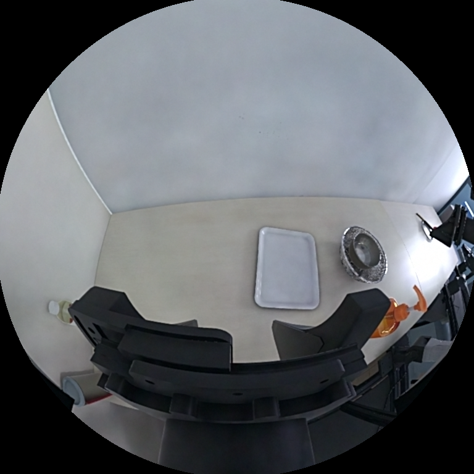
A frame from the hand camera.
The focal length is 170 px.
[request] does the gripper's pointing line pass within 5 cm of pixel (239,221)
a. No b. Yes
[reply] b.
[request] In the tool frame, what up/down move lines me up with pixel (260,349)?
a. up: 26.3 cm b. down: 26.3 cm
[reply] b.
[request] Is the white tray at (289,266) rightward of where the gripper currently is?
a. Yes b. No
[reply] a.
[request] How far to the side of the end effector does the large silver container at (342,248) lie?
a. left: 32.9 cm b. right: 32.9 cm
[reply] b.
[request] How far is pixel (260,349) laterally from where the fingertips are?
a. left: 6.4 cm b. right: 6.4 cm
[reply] b.
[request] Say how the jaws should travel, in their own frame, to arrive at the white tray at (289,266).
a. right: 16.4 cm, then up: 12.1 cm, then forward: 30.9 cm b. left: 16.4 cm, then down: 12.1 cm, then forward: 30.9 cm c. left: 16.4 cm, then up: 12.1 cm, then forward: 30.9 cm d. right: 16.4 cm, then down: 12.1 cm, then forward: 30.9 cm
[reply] d.
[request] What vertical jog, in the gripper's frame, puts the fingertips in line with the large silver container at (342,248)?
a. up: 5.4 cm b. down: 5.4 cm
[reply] b.
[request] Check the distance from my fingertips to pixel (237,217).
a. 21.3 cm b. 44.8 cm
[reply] b.
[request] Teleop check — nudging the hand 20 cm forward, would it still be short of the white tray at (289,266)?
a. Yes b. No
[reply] a.
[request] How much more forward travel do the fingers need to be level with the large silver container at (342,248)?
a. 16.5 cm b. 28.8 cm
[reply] b.
